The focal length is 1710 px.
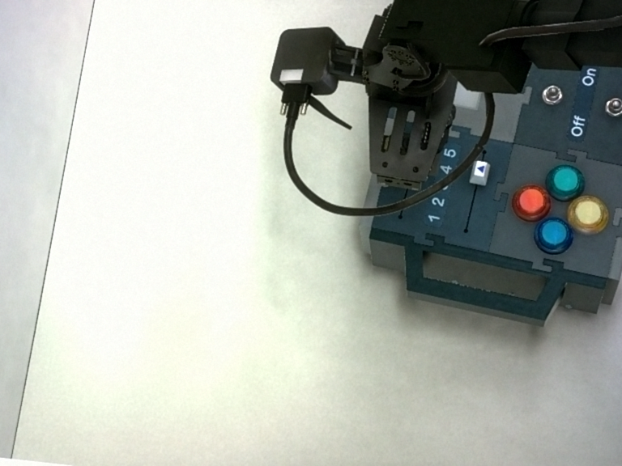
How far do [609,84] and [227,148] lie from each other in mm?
349

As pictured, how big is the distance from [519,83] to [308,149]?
417mm

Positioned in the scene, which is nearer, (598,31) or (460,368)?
(598,31)

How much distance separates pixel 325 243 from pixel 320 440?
0.586 feet

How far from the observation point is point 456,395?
4.825 ft

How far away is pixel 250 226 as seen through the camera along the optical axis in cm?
153.5

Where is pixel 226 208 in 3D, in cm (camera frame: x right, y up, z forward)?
(-7.6, 2.2, 154.2)

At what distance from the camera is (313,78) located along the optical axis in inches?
51.39

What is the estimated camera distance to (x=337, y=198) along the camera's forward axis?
153.7cm

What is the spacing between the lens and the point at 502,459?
1450 millimetres

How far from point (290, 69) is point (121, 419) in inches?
14.32

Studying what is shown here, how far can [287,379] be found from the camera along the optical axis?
1.486m

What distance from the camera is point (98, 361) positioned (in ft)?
4.936

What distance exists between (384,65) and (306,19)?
366mm

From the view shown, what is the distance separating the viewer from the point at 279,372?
4.885 feet

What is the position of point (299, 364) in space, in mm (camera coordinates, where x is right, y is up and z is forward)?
(-10, -115, 1490)

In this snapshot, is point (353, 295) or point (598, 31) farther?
point (353, 295)

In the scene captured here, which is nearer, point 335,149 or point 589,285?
point 589,285

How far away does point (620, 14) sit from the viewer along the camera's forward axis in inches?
43.88

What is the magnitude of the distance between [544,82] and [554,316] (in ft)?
0.666

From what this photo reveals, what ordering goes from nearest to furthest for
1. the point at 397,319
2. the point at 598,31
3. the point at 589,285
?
the point at 598,31 → the point at 589,285 → the point at 397,319

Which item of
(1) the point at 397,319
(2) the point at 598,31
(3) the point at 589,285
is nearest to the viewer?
(2) the point at 598,31

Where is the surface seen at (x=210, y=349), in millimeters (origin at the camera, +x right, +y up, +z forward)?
(-88, -103, 1500)
